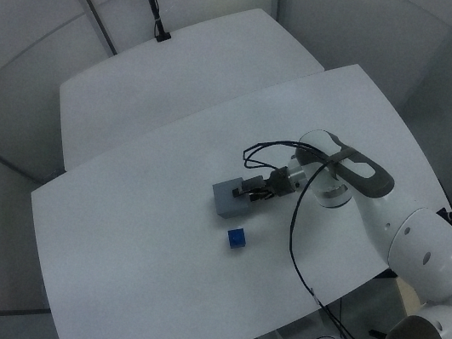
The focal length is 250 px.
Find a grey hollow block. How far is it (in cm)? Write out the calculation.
Pixel: (222, 203)
Opposite edges: (227, 180), (236, 217)
Span in the image = √((236 - 227)² + (217 - 180)²) = 38 px
Actual span ≈ 11.3 cm
Distance = focal length × actual span / span in the image = 250 × 11.3 / 38 = 74.3 cm
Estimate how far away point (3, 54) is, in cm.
77.2
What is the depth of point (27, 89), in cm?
102.8
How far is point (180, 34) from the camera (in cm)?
107.6
